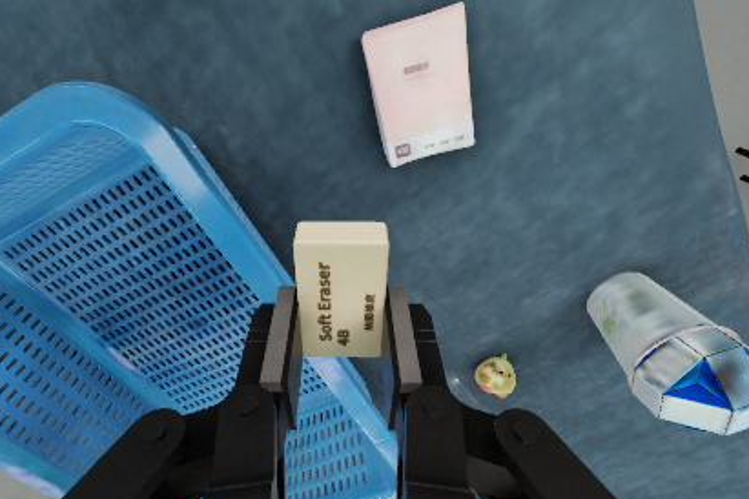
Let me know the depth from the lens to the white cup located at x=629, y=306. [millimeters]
305
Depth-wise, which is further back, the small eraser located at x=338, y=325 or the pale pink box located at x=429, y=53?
pale pink box
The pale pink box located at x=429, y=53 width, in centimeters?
5.4
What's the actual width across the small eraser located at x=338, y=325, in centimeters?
2.5
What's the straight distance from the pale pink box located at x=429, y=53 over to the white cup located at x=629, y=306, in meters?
0.235
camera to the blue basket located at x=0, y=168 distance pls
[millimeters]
169
